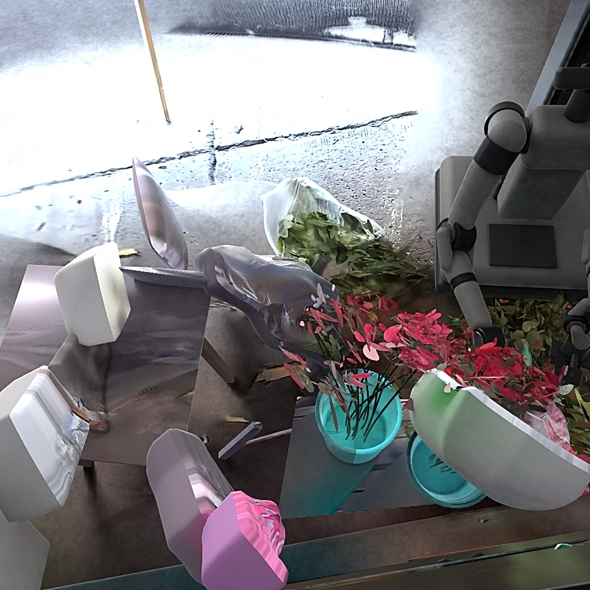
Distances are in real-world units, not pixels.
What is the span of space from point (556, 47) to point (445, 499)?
1.094 meters

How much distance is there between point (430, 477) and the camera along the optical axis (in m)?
1.342

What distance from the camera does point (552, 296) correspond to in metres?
1.660

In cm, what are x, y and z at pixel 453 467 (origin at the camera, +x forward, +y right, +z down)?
(84.8, 25.7, 28.0)

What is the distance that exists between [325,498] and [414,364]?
0.520m

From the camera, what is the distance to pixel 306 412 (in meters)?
1.444

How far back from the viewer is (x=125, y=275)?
1.359 meters

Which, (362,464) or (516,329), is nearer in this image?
(362,464)

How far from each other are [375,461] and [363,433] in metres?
0.077

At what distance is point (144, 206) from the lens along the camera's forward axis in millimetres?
1300

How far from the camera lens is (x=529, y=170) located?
136.8 cm

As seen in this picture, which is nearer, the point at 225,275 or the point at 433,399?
the point at 433,399

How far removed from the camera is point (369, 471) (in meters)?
1.365

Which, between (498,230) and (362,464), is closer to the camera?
(362,464)

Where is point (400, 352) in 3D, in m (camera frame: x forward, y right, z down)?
(1.035, 0.210, 0.115)

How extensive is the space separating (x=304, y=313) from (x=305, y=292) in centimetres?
9.1

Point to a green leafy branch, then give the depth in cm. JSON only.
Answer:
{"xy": [354, 282], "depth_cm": 177.7}

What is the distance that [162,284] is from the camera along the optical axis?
133.7 cm
